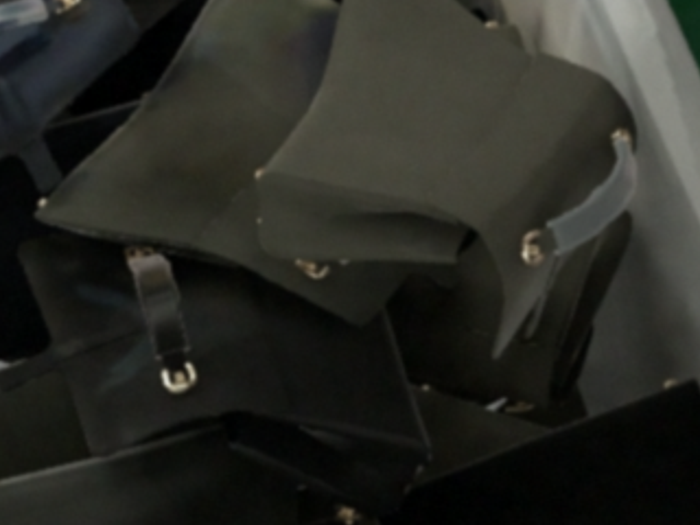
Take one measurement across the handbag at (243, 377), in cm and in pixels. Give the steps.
Actual size: about 26.7 cm
Edges: (50, 335), (419, 416)
Size in the image = sqrt((419 - 50)^2 + (416 - 335)^2) = 378 px
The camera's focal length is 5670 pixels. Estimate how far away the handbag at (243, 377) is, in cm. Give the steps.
Depth = focal length * actual size / size in the image = 5670 * 26.7 / 378 = 400.5 cm
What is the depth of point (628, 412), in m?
3.937
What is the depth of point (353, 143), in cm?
390.0
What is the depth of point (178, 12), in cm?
419.4
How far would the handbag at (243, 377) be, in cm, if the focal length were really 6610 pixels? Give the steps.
Depth = focal length * actual size / size in the image = 6610 * 26.7 / 378 = 466.9 cm
